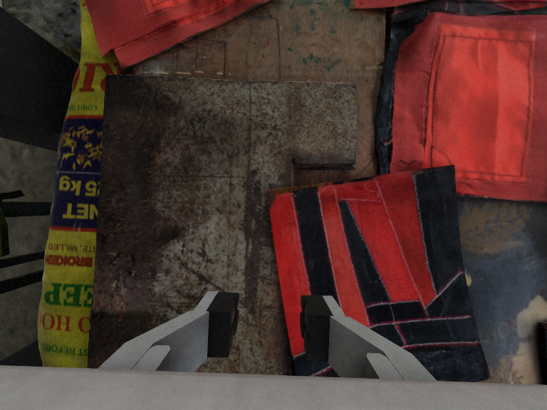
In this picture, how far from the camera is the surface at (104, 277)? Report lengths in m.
0.180 m.

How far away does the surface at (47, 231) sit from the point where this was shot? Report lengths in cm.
95.4 cm.

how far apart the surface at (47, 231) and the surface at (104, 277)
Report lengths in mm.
1373 mm.

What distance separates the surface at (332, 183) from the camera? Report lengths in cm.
18.8 cm.

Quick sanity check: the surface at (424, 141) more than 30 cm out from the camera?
Nope.

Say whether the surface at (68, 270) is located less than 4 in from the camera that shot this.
Nope.

